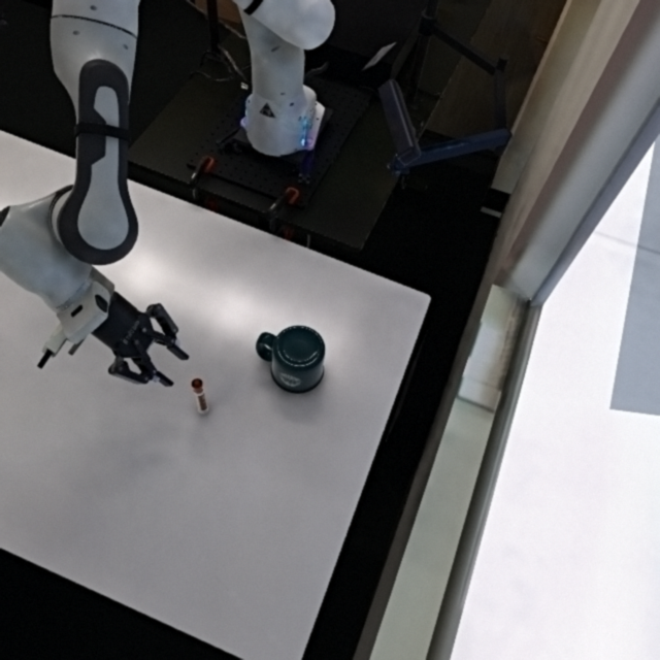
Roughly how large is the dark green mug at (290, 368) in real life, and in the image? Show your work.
True size ≈ 12.8 cm
Opposite edges: (290, 327), (290, 392)
Apparent size = 392 − 327 = 65 px
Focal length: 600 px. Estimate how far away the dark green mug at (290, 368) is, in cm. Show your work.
Distance = focal length × true size ÷ apparent size = 600 × 12.8 ÷ 65 = 118.2 cm
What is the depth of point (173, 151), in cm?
143.0
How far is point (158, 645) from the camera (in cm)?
164.9
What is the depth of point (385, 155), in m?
1.488
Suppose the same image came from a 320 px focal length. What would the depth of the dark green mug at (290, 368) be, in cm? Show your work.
Distance = focal length × true size ÷ apparent size = 320 × 12.8 ÷ 65 = 63.0 cm
